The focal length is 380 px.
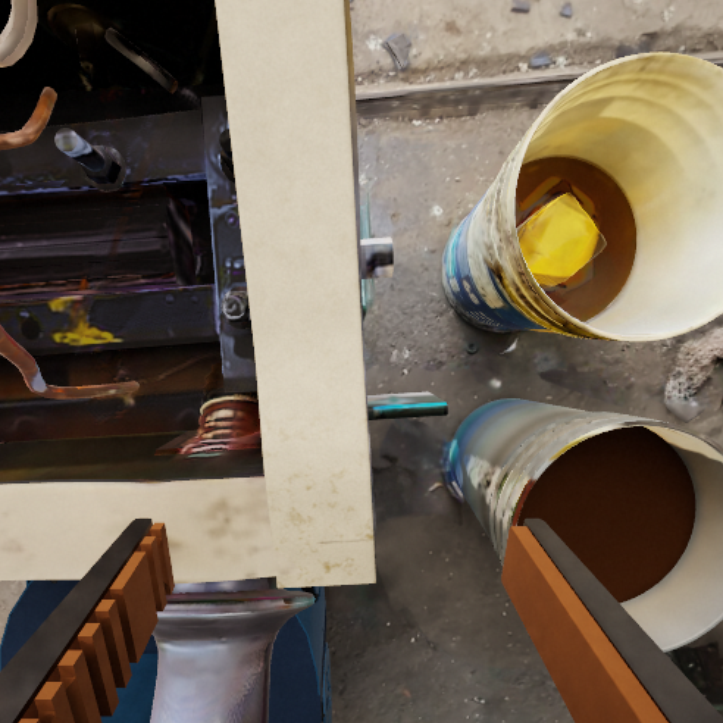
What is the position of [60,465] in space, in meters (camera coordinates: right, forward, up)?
(-0.198, 0.232, -0.069)

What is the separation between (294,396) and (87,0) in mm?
255

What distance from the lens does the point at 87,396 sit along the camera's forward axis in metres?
0.250

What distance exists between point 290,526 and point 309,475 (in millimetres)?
26

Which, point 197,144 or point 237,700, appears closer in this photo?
point 237,700

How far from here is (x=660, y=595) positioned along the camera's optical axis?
22.08 inches

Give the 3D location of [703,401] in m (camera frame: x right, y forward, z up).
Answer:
(0.707, 0.864, -0.091)

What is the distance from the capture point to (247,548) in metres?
0.165

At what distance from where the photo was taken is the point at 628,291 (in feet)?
2.133

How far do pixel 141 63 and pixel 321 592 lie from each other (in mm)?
821

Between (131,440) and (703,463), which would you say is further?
(703,463)

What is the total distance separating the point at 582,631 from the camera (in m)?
0.055

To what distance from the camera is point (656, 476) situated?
568mm

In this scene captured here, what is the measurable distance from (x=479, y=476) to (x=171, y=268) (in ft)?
1.813

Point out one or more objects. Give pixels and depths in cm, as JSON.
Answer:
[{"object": "metal floor rail", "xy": [481, 96], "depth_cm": 80.8}]

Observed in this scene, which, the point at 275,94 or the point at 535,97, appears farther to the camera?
the point at 535,97

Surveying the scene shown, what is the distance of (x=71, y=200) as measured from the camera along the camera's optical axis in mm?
258

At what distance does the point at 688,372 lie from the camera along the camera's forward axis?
2.800 ft
